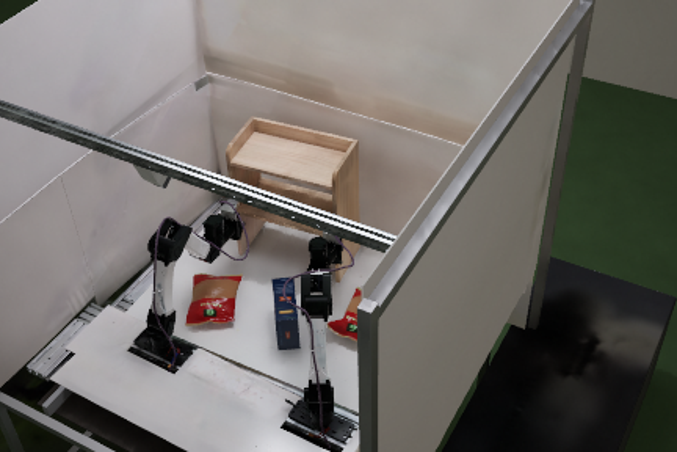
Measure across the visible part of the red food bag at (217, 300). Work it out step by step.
True size ~ 14.9 cm
Opposite edges: (193, 296), (234, 303)
Size in the image = sqrt((234 - 193)**2 + (303 - 296)**2) = 42 px
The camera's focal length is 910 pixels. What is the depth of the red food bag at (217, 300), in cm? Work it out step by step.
Depth = focal length * true size / size in the image = 910 * 14.9 / 42 = 322.8 cm
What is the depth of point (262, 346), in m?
3.02
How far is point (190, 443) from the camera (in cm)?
274.0
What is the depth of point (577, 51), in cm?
259.5
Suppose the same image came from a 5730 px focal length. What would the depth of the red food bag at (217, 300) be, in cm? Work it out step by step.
Depth = focal length * true size / size in the image = 5730 * 14.9 / 42 = 2032.8 cm
